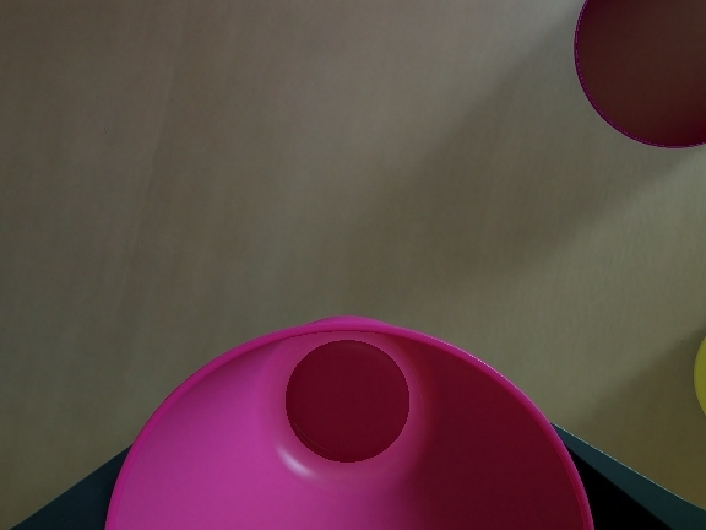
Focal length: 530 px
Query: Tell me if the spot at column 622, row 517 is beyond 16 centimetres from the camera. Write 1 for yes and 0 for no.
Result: 0
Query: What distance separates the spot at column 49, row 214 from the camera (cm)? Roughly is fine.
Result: I'd say 20 centimetres.
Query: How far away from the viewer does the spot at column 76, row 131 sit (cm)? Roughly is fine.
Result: 20 centimetres, roughly.
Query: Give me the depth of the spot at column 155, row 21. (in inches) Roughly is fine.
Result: The camera is 8 inches from the spot at column 155, row 21.
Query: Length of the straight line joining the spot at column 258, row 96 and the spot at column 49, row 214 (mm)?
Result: Estimated: 93 millimetres.
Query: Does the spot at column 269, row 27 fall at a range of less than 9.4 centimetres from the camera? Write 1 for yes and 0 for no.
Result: 0
